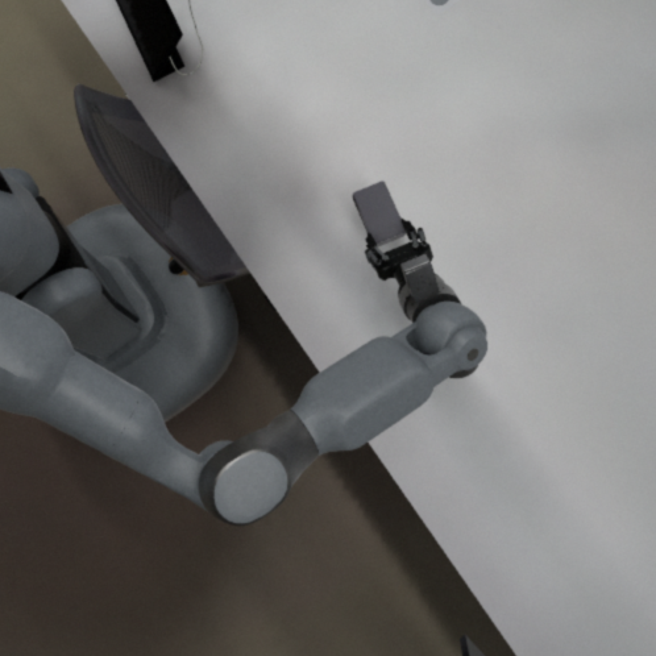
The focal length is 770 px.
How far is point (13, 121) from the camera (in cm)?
238.1
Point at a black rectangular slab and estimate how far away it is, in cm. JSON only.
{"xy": [154, 33], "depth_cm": 147.6}
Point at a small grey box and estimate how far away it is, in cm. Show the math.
Pixel: (389, 228)
Edges: (367, 186), (391, 241)
Apparent span = √((391 - 367)² + (241 - 186)²) = 60 px
Physical span ≈ 10.3 cm
Depth = focal length × physical span / apparent span = 770 × 10.3 / 60 = 132.2 cm
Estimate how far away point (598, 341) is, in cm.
132.2
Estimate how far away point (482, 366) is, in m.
1.343
